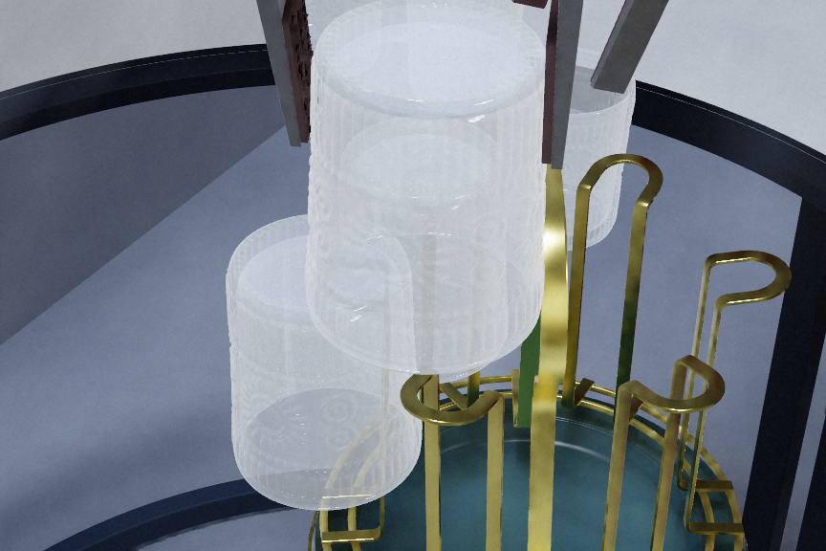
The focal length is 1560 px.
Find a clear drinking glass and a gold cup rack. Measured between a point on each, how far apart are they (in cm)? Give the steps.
Clear drinking glass: at (417, 89), depth ≈ 44.7 cm
Gold cup rack: at (489, 442), depth ≈ 57.8 cm
Offset in the image plane ≈ 11.7 cm
Depth offset = 57.8 − 44.7 = 13.1 cm
Distance = √(offset in the image plane² + depth offset²) = √(11.7² + 13.1²) = 17.6 cm
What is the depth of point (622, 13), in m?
0.799
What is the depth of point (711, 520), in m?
0.693
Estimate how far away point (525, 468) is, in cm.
74.8
